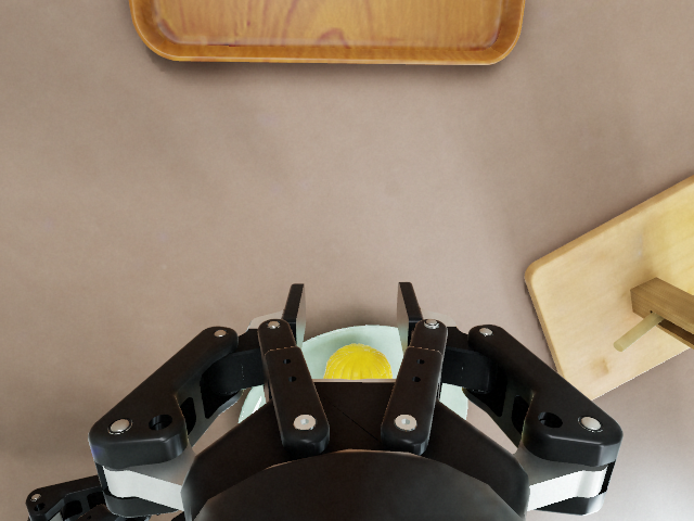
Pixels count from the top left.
pixel (659,74) range from camera: 12.0 inches
distance to pixel (536,341) minus distance to pixel (137,54): 5.1 inches
pixel (72,395)–pixel (126,125) distance: 7.7 inches
distant one of pixel (126,125), pixel (273,481): pixel (126,125)
depth reading for pixel (72,395): 12.3 inches
camera range to pixel (570,166): 12.5 inches
distance from pixel (273,481) to pixel (659,74): 14.3 inches
